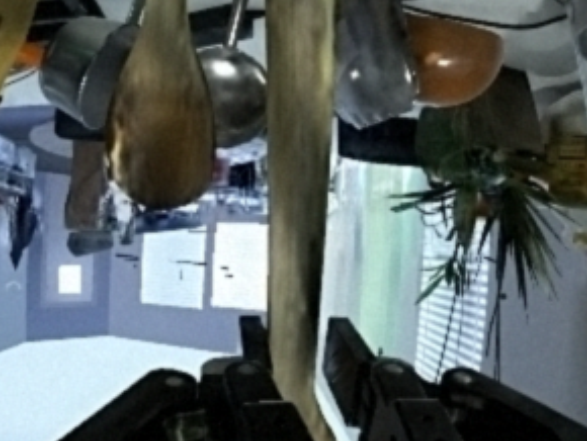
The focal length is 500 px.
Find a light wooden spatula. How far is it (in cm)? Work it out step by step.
Location: (304, 108)
Opposite edges: (267, 176), (329, 175)
Size in the image = sqrt((329 - 267)**2 + (176 - 175)**2) = 62 px
True size ~ 2.1 cm
Depth = focal length * true size / size in the image = 500 * 2.1 / 62 = 16.9 cm
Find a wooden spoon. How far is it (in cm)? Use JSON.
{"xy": [179, 130], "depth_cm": 25.5}
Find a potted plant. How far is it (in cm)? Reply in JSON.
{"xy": [492, 132], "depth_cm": 60.6}
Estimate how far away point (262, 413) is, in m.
0.10
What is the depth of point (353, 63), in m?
0.21
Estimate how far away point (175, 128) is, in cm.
25.5
